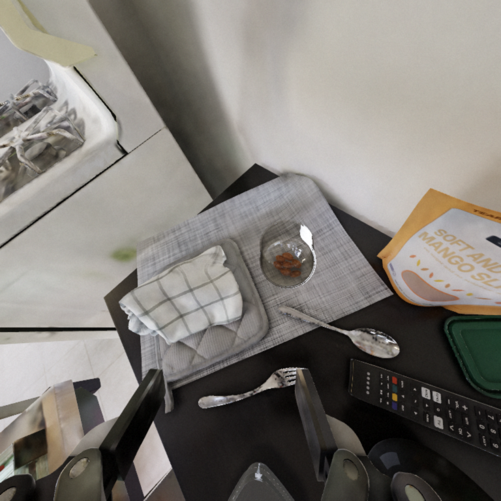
Prompt: How big is the gap between the gripper tips and the clear container at (282, 236), in mm?
Response: Straight-line range from the fingertips to the clear container at (282, 236): 218 millimetres.

Prompt: to point at the silver fork at (280, 378) how must the gripper move in left right and up down
In mm, please.
Response: The in-plane displacement between the gripper axis and the silver fork at (280, 378) amounts to 58 millimetres to the right and 141 millimetres down.

Prompt: Do we move right or left to line up with the silver spoon at (387, 348)?
Response: Horizontally, the silver spoon at (387, 348) is offset from the gripper to the right.

Prompt: the depth at the silver spoon at (387, 348), in mm?
Response: The silver spoon at (387, 348) sits 237 millimetres from the camera.

Prompt: How far in front of the tool tip does the white checkered towel at (186, 299) sit along the gripper's pointing direction, ignoring sideways offset, in mm?
Response: In the gripper's forward direction, the gap from the tips to the white checkered towel at (186, 299) measures 142 millimetres.

Prompt: From the wrist camera, does the point at (482, 211) show up left or right of the gripper?
Response: Relative to the end effector, the point at (482, 211) falls on the right.

